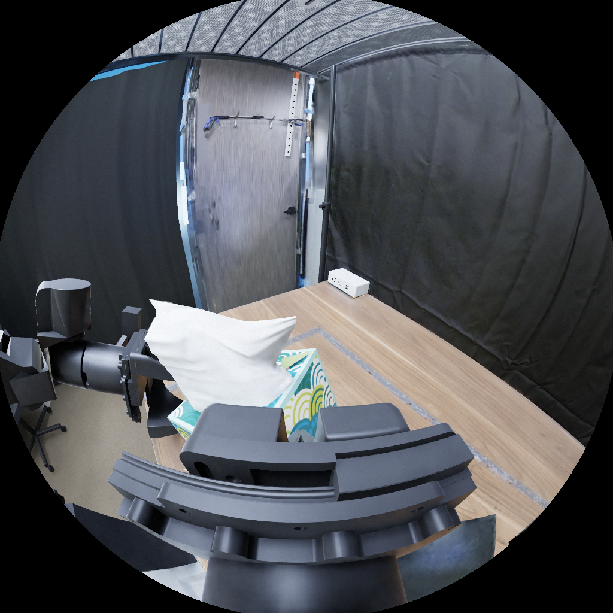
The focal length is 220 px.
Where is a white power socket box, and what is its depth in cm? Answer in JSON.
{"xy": [346, 278], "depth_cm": 72.9}
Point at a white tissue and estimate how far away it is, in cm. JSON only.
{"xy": [218, 370], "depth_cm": 12.2}
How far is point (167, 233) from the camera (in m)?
1.27
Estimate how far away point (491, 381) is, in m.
0.39
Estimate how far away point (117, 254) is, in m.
1.08
